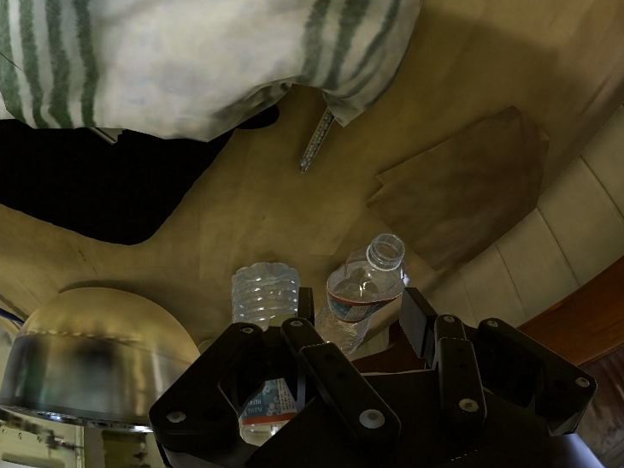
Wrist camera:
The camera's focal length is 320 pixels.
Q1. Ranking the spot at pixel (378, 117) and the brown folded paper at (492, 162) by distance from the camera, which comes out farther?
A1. The brown folded paper at (492, 162)

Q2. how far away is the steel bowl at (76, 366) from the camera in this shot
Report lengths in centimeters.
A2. 18.5 cm

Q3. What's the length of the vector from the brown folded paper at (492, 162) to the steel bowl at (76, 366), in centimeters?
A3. 35.2 cm

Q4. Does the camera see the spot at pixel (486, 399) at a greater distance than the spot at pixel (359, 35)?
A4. No

